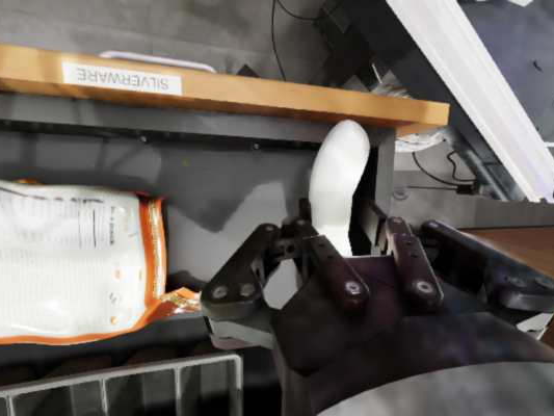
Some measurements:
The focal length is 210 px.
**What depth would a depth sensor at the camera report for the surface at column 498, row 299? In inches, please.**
2.9in

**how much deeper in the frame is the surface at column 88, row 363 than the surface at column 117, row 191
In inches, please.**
1.3in

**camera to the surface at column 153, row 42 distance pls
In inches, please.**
35.5in

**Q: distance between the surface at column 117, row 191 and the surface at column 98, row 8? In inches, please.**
44.5in

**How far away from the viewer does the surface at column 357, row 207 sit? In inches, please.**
9.8in

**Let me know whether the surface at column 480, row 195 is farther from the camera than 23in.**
no

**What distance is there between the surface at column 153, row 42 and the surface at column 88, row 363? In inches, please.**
43.6in

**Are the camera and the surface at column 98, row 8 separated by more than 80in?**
no

